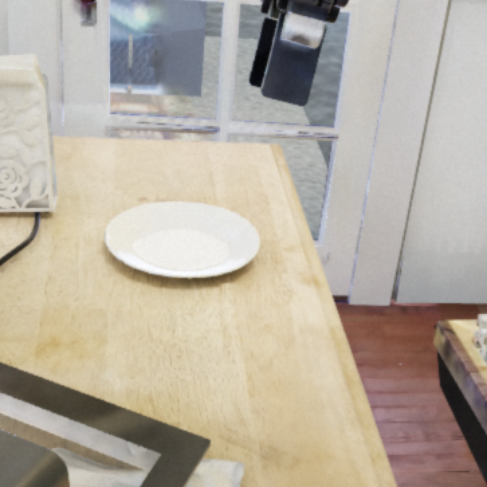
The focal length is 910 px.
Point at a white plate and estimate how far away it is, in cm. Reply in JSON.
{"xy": [171, 247], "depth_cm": 101.9}
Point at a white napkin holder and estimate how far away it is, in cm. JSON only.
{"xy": [31, 124], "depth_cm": 99.3}
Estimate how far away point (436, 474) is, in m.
2.068
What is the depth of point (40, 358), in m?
0.830
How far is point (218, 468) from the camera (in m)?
0.707
